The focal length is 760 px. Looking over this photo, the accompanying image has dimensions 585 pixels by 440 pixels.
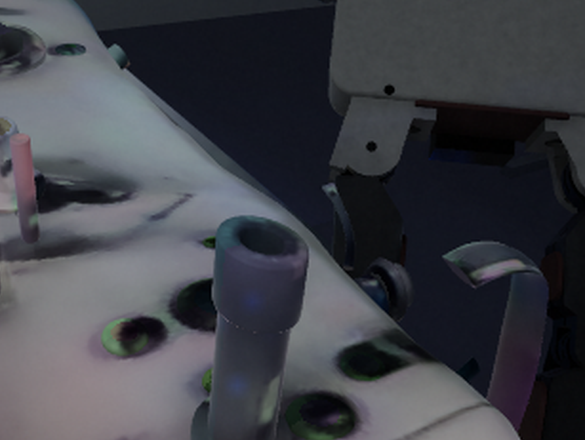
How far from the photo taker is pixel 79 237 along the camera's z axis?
167 mm

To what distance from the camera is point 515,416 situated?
0.180 m

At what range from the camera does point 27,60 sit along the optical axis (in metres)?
0.268

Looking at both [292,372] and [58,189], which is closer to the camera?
[292,372]

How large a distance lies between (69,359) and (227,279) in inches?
2.12

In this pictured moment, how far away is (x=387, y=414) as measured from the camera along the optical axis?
5.11 inches

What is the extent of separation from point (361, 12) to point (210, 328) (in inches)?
10.04

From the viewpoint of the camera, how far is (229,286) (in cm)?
10.0

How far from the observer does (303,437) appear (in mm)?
124

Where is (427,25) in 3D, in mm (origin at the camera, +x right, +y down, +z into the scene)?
(65, -94, 362)

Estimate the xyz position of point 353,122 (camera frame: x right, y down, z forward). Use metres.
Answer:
(0.029, -0.046, 0.357)

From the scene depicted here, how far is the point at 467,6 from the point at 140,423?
294 millimetres

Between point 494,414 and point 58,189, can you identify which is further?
point 58,189

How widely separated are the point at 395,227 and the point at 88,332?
221 mm

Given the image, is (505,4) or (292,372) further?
(505,4)

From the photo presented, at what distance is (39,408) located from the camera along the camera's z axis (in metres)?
0.130

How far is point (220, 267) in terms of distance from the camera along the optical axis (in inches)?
3.98
